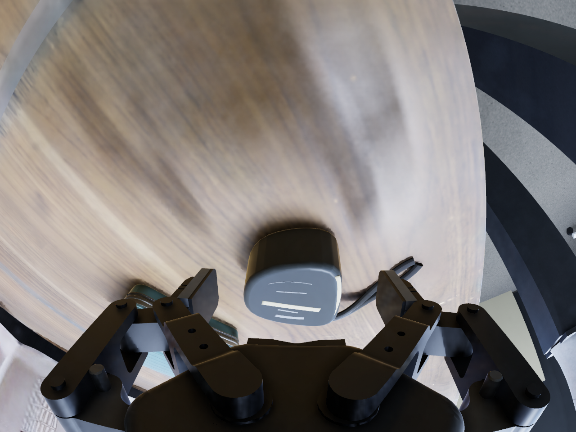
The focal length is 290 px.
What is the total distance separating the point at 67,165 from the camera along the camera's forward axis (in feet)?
0.45

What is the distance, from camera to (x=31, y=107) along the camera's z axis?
0.356ft

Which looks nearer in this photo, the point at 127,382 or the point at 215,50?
the point at 127,382

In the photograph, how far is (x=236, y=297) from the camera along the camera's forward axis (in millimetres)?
217

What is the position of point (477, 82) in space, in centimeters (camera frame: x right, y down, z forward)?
(39.4, -27.7, 45.7)

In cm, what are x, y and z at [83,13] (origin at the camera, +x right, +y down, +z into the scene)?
(-9.1, -9.0, 8.1)

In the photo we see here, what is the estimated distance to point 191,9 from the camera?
3.44 inches

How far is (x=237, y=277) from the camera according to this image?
19.9 cm

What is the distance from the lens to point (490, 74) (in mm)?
388

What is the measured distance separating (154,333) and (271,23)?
127 millimetres

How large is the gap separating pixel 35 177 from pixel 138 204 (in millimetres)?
88

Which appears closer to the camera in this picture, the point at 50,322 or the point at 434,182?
the point at 434,182

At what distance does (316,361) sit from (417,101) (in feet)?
0.36

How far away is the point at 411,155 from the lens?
12.9 centimetres

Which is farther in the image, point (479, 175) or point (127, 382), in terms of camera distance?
point (479, 175)

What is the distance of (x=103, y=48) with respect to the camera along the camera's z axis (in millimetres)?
94

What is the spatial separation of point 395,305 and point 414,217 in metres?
0.06
